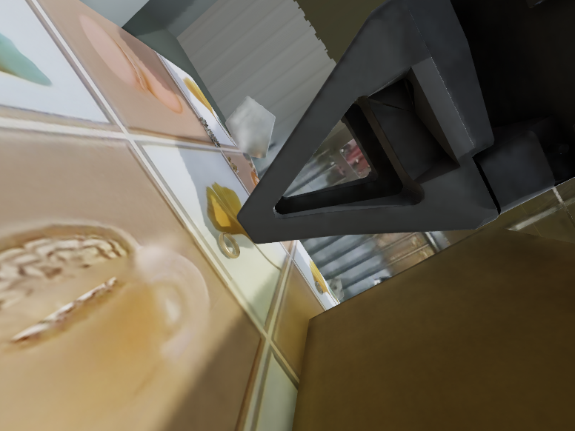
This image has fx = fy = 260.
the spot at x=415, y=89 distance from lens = 7.1 cm
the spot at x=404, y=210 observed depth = 8.3 cm
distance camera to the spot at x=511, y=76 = 7.8 cm
